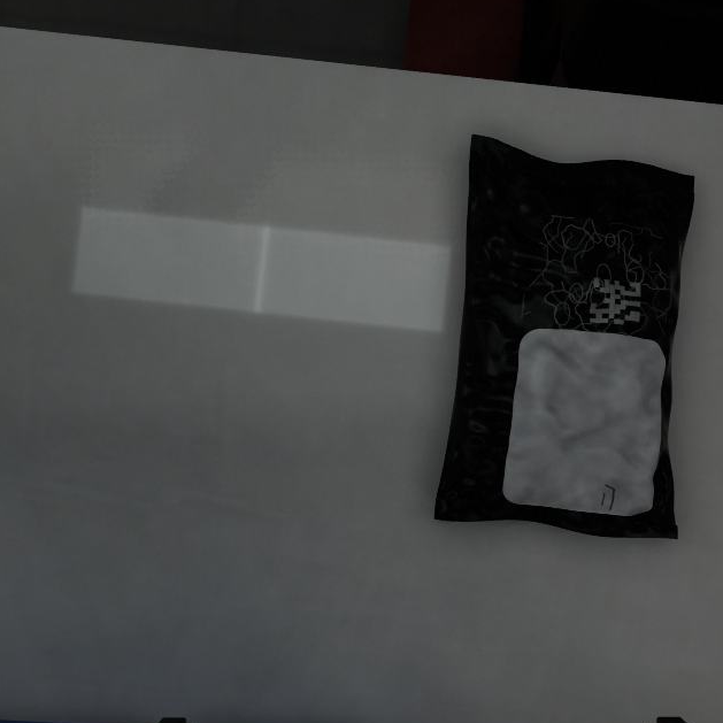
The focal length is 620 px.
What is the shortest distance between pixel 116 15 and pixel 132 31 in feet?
0.096

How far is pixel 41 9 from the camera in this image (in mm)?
831

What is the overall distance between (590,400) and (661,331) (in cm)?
3.6

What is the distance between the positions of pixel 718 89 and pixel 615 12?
0.375 feet

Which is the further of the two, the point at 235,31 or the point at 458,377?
the point at 235,31

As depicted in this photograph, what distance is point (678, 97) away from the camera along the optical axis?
478 mm

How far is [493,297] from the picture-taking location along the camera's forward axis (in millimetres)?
209

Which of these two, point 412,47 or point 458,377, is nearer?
point 458,377

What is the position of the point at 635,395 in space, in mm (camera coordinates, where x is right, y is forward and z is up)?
(89, 199, -11)

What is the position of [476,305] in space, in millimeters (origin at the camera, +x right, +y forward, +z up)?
(39, 211, 19)

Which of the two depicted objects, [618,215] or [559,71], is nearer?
[618,215]

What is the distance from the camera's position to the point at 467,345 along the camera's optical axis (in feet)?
0.693

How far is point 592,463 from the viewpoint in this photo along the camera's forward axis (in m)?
0.200

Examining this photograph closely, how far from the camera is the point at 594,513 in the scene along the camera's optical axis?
0.205m

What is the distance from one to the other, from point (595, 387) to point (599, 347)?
0.51 inches

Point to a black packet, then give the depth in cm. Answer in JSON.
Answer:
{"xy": [598, 348], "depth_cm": 20.0}

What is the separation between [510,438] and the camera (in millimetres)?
203

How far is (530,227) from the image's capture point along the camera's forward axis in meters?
0.211
